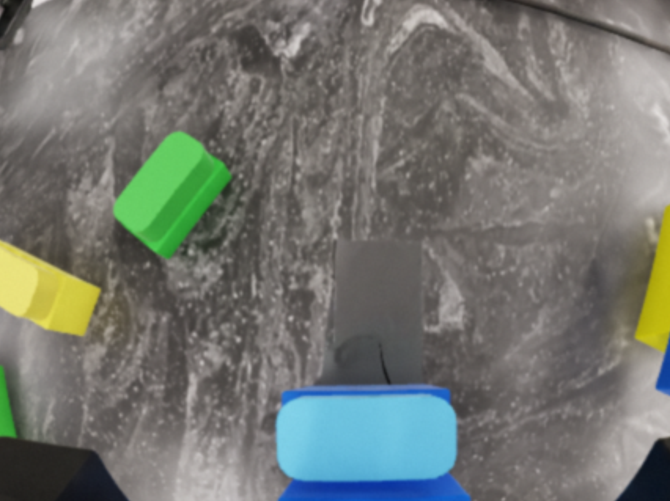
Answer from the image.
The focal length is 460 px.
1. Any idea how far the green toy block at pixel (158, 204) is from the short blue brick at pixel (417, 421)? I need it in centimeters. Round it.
approximately 17 cm
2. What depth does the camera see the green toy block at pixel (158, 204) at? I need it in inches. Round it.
approximately 9 in
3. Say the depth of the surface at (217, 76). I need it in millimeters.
approximately 298 mm
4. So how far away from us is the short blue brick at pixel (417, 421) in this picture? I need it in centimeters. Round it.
approximately 14 cm
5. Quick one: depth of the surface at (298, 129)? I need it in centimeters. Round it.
approximately 28 cm
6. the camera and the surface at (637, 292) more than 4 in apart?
yep
